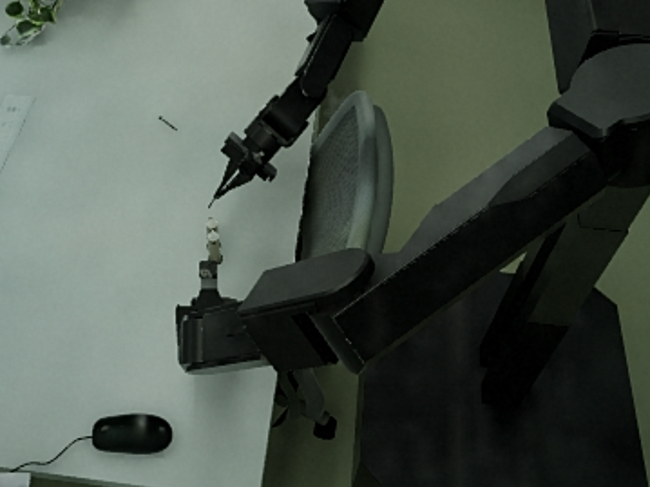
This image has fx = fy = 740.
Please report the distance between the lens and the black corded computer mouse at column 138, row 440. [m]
The black corded computer mouse at column 138, row 440 sits about 1.04 metres away.

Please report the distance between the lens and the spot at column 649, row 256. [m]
The spot at column 649, row 256 sits about 2.32 metres away.

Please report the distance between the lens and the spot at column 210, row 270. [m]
The spot at column 210, row 270 sits about 1.05 metres away.

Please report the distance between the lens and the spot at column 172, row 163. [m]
The spot at column 172, row 163 sits about 1.41 metres away.

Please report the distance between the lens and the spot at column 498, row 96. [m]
The spot at column 498, row 96 sits about 2.71 metres away.

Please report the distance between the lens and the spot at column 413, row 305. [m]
The spot at column 413, row 305 sits about 0.77 metres away.

